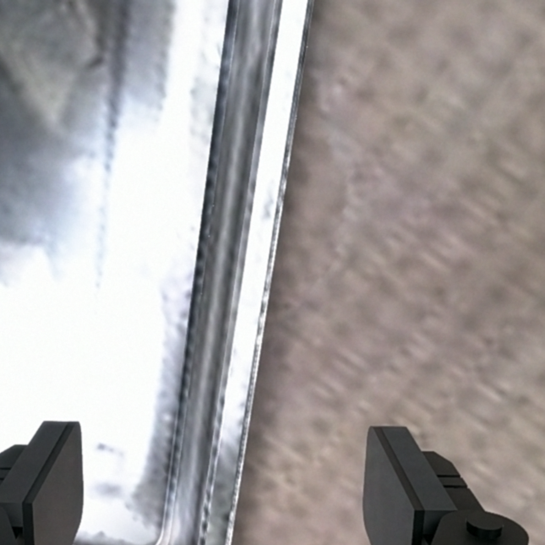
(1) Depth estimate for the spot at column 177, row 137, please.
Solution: 7.7 inches.
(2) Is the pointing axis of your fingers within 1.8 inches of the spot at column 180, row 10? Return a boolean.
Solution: False
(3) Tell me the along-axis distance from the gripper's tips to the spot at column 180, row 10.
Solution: 2.4 inches.
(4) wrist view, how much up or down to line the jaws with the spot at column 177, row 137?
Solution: 2.5 inches up.
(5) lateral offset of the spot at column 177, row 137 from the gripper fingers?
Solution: 0.5 inches left.
